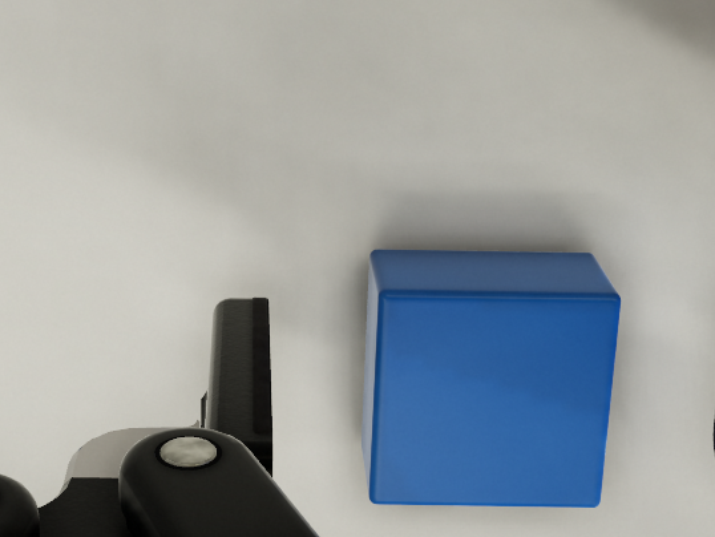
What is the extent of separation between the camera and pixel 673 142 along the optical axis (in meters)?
0.178

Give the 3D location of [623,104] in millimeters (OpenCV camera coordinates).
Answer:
(33, -21, 176)

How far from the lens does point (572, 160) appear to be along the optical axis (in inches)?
7.02

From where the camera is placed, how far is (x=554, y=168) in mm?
178

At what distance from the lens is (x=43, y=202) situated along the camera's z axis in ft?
0.575

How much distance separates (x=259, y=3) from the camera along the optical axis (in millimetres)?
168

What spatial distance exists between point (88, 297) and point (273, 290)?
0.079 feet

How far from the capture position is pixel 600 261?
184 millimetres

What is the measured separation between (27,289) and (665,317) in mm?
84

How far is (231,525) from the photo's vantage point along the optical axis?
110mm

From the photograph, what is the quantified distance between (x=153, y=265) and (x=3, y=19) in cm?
3.7

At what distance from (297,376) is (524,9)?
0.057 m

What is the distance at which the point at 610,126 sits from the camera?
0.177 meters

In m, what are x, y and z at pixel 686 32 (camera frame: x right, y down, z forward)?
(0.040, -0.029, 0.173)

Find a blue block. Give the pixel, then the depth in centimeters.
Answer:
[480, 384], 17.2 centimeters
